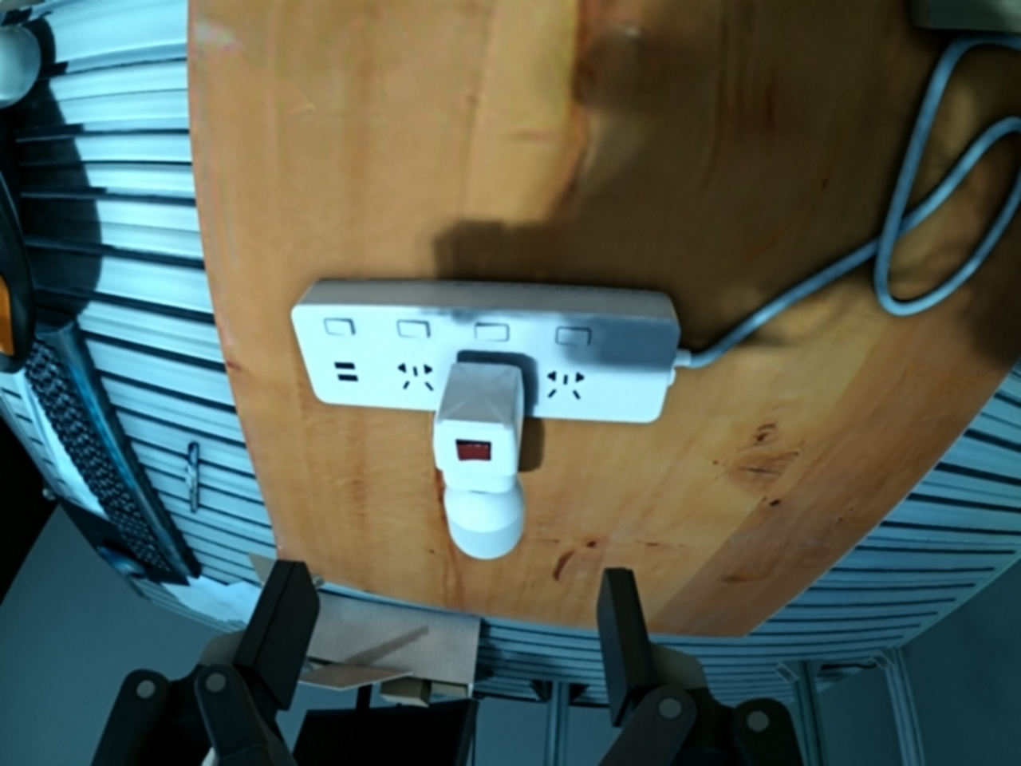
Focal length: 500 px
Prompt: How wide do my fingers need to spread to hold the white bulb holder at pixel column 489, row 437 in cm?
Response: approx. 4.3 centimeters

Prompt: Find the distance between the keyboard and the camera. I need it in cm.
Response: approx. 39.1 centimeters

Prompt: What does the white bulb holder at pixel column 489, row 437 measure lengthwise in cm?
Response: approx. 6.6 centimeters

